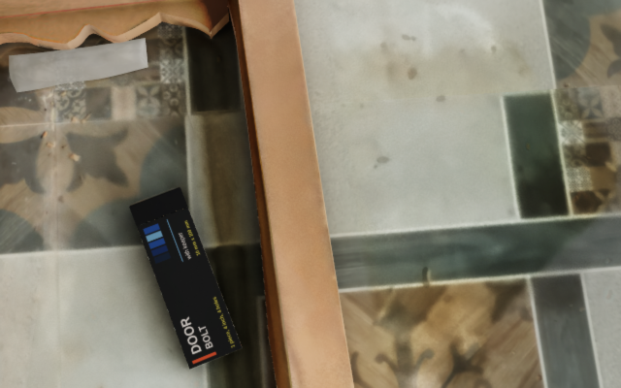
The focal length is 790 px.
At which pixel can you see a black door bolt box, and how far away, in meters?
[186, 289], 0.683 meters

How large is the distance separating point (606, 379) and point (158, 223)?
426mm

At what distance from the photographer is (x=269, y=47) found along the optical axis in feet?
2.381

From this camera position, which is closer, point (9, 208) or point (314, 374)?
point (314, 374)

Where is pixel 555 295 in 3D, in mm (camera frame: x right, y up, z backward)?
(226, -93, -724)

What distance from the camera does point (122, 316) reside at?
69.4 cm

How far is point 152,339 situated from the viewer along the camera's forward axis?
2.269 feet

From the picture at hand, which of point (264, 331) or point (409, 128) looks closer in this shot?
point (264, 331)

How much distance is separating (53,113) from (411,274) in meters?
0.363

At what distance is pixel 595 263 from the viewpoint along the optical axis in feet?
2.405

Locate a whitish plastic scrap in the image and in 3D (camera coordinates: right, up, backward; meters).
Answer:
(51, 73), at (-0.239, 0.112, -0.727)

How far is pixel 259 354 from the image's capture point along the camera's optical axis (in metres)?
0.695

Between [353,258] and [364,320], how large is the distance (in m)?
0.057

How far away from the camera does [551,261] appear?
0.731 metres

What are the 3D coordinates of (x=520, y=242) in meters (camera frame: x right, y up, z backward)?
(0.196, -0.046, -0.733)

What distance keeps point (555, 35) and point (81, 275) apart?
50.9cm

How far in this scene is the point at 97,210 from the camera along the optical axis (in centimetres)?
71.3

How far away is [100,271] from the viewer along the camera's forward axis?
0.702m
